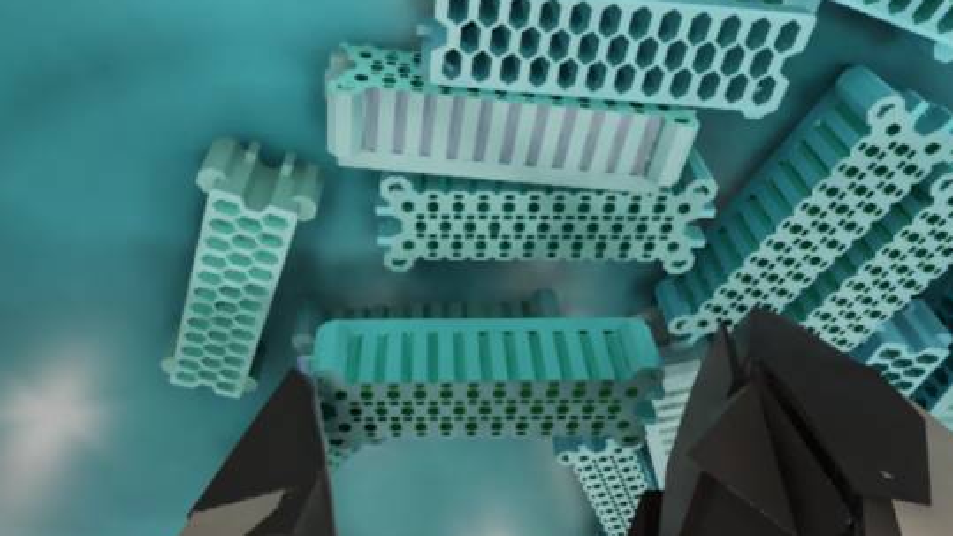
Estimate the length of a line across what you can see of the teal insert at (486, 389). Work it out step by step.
Physical size ≈ 1.8 cm
Endpoints: (486, 318), (487, 436)
Size in pixels = √((487 − 486)² + (436 − 318)²) = 118 px
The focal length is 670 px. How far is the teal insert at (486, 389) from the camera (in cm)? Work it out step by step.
Distance = focal length × physical size ÷ size in pixels = 670 × 1.8 ÷ 118 = 10.2 cm
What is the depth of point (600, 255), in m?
0.110
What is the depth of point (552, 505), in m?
0.180
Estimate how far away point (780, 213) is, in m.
0.106
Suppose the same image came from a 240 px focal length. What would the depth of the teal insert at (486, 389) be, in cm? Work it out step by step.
Distance = focal length × physical size ÷ size in pixels = 240 × 1.8 ÷ 118 = 3.7 cm
